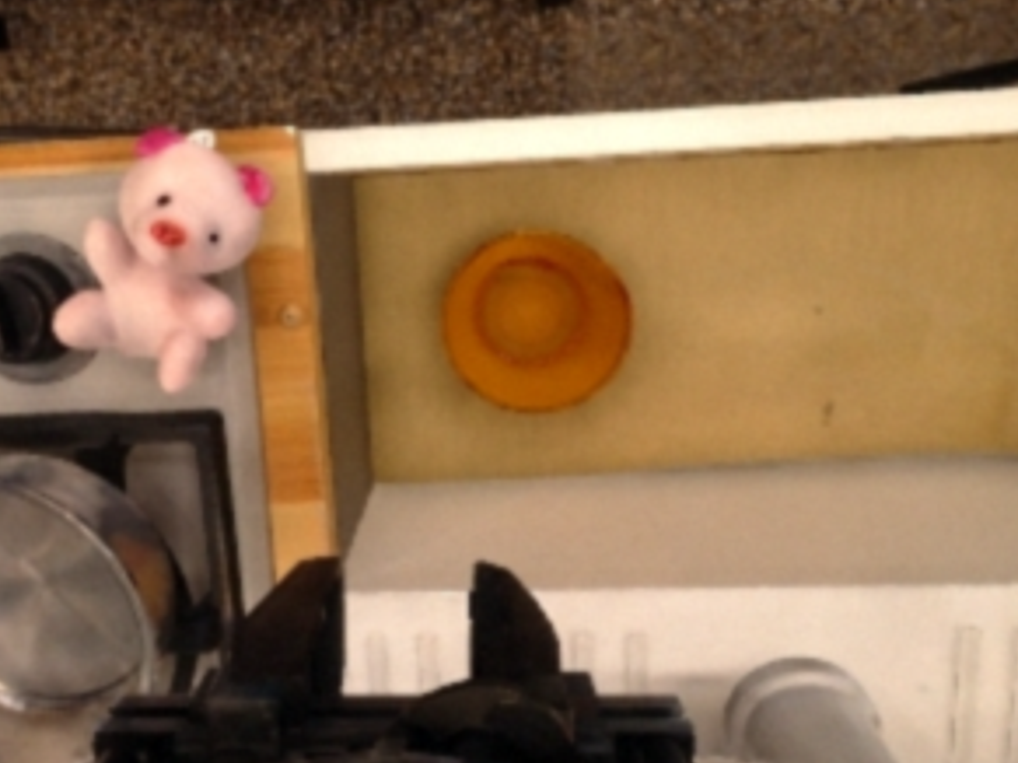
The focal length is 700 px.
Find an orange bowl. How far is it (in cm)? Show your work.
Position in the image: (540, 355)
Edge pixels: (440, 320), (633, 320)
Span in the image = 633 - 440 = 193 px
Actual span ~ 8.1 cm
Depth = focal length * actual span / span in the image = 700 * 8.1 / 193 = 29.4 cm
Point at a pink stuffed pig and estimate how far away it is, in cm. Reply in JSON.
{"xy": [166, 309], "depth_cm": 19.9}
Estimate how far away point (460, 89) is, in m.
0.73
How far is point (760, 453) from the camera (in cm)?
33.1
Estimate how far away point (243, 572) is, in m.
0.24
